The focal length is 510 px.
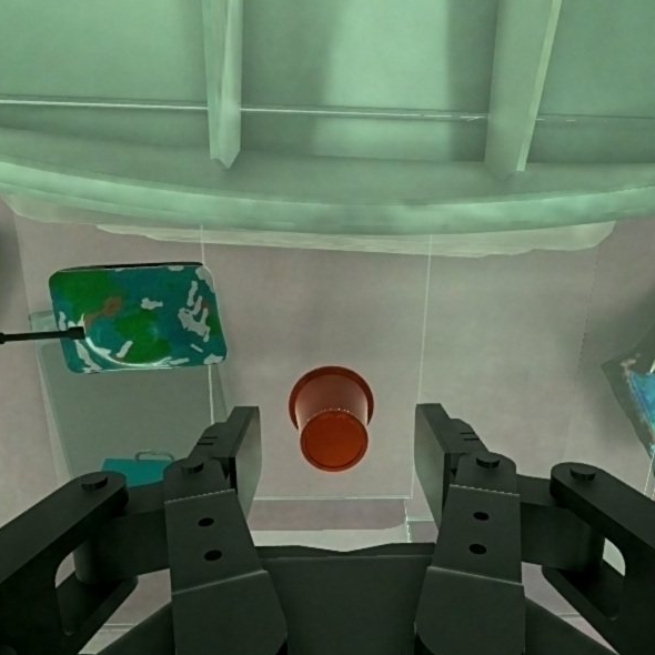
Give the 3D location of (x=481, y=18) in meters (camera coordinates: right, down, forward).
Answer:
(0.034, -0.069, 0.117)

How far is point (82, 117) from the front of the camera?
12.0cm

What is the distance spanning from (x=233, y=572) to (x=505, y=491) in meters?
0.06

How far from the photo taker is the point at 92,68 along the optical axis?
0.12 meters

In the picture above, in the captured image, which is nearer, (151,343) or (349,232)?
(349,232)

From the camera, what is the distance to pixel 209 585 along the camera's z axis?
6.4cm

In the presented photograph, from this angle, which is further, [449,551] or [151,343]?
[151,343]

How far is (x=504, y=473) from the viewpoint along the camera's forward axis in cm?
10.5

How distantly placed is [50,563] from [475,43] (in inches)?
5.26

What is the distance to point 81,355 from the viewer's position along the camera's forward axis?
16.0cm

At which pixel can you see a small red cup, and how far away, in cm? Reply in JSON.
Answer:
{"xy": [316, 403], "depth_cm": 16.5}

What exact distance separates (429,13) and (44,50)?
0.09 m

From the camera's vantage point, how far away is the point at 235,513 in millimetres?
84

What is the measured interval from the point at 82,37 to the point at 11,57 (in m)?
0.02

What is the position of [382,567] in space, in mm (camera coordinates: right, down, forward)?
(9, 38, 78)

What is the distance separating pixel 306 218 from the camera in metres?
0.10

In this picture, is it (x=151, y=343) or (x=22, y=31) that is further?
(x=151, y=343)

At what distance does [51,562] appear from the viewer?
8.5 centimetres
